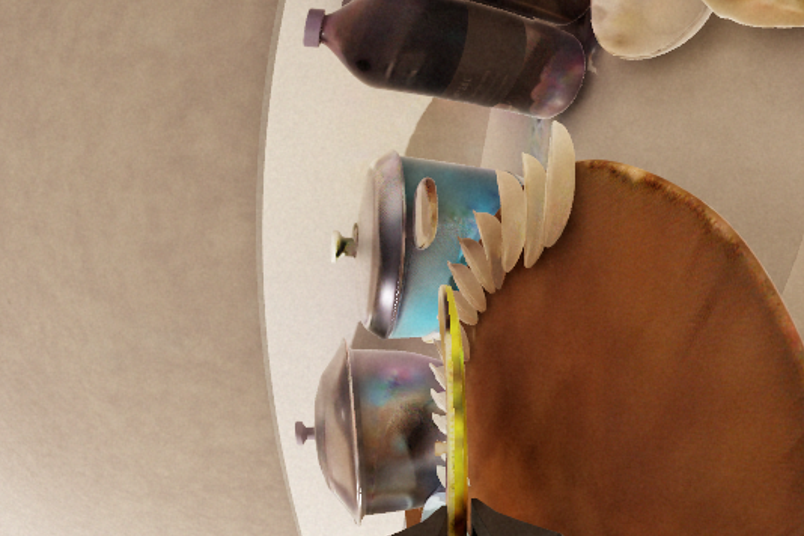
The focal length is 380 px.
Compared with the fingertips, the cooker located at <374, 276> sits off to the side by nine centimetres left.
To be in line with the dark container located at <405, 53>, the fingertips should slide five centimetres left.
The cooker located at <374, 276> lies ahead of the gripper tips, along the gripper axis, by twenty-five centimetres.
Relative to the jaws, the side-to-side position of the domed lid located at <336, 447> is seventeen centimetres left.
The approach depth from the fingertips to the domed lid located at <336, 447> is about thirty-five centimetres.
